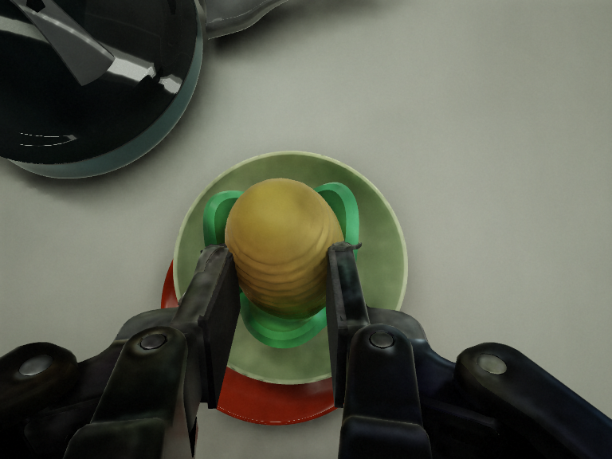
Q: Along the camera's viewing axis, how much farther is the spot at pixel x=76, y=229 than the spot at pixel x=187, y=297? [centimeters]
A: Looks like 9.8 centimetres.
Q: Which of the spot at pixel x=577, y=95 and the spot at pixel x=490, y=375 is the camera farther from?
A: The spot at pixel x=577, y=95, I'd say.
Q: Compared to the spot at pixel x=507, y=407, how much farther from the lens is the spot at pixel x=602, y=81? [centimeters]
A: Looks like 13.4 centimetres.
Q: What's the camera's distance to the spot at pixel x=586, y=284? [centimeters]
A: 18.7 centimetres from the camera.
